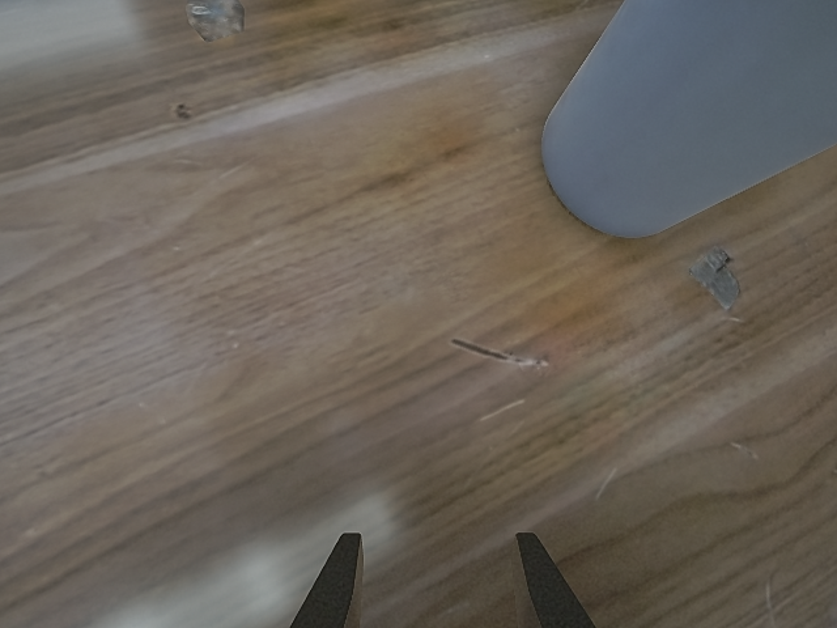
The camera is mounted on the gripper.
Question: The gripper needs to line up with the spot at pixel (310, 364); what side-to-side move does that take in inches? Reply in plain English.
Answer: My estimate is 1.6 in left.

Question: Fingertip proximity: the spot at pixel (147, 462) or the spot at pixel (15, 339)? Reply in plain English.
Answer: I'd say the spot at pixel (147, 462).

Question: Ignoring left-right and up-down, how far ahead of the fingers along the tool axis is the spot at pixel (310, 364) in inches? Reply in plain English.
Answer: Roughly 3.0 in.

